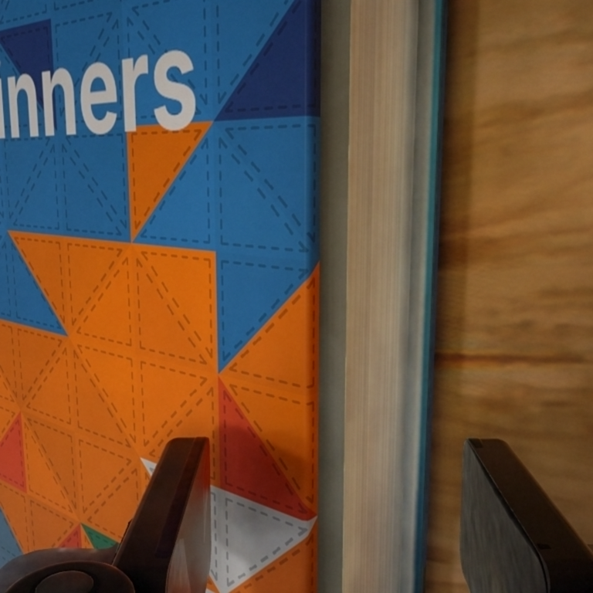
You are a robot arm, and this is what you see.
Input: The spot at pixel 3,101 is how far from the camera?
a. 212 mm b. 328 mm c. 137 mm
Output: c
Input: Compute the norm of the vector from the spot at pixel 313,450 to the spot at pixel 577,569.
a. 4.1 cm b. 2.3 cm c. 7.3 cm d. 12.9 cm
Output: a
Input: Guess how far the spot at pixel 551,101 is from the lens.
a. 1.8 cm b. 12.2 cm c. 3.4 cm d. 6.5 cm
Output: b
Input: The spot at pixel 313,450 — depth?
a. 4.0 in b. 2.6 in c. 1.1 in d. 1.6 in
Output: a
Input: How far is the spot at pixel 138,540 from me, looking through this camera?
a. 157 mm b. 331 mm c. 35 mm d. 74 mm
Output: d
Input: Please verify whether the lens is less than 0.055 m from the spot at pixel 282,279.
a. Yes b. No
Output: b
